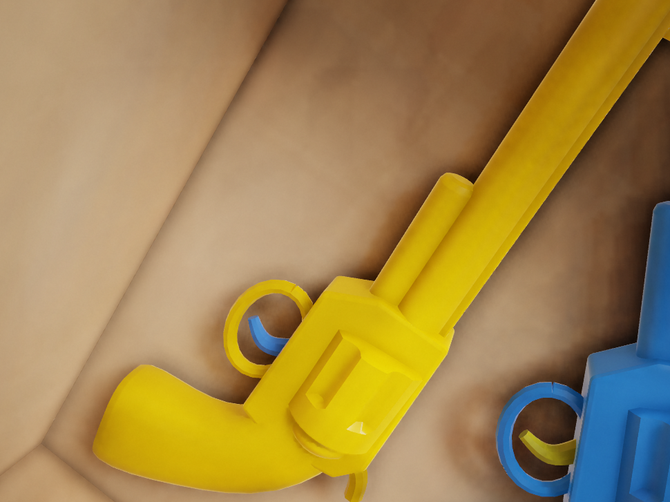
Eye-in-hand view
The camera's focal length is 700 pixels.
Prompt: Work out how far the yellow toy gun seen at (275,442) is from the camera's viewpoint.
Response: Roughly 199 millimetres from the viewpoint.

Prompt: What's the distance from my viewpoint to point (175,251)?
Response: 217 millimetres from the camera.

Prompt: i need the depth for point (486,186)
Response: 162 millimetres.

